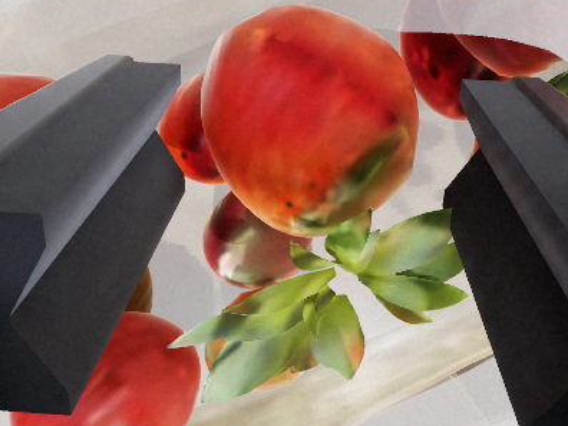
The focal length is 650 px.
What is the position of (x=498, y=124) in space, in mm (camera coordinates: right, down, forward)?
(26, -11, 80)

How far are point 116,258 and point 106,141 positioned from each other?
0.016m

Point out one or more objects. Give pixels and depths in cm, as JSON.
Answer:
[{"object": "strawberry", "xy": [304, 151], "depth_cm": 9.8}]

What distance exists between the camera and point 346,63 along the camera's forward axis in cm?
10.5

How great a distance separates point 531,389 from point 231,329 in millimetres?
51

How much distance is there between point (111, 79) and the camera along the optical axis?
92 mm

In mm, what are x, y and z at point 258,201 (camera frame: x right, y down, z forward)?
(-4, -2, 103)

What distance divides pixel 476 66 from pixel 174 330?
7.8 centimetres

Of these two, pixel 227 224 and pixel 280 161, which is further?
pixel 227 224

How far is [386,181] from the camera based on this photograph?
4.12 inches

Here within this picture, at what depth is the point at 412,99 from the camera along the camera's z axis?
0.365 feet

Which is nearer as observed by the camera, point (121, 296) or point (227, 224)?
point (121, 296)

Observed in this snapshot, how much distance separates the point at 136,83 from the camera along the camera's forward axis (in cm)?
9.0

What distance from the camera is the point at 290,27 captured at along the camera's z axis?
106 millimetres

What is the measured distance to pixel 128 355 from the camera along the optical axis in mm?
118

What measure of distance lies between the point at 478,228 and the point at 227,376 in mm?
48

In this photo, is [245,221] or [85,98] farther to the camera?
[245,221]

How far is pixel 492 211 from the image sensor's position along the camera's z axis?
8.8 cm
